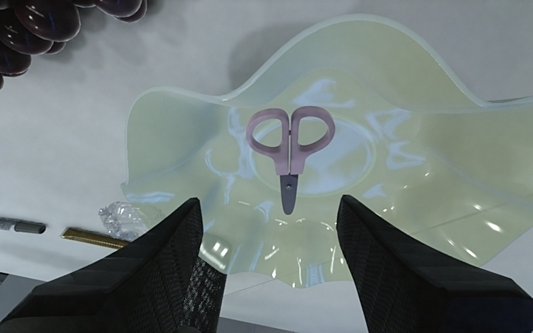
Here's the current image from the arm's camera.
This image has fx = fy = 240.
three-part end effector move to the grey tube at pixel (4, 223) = left 354 mm, then down 133 mm, then forward 157 mm
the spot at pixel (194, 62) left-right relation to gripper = left
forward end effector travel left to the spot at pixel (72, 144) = 81 mm
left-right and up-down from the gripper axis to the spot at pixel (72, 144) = left 159 mm, then up 7 mm
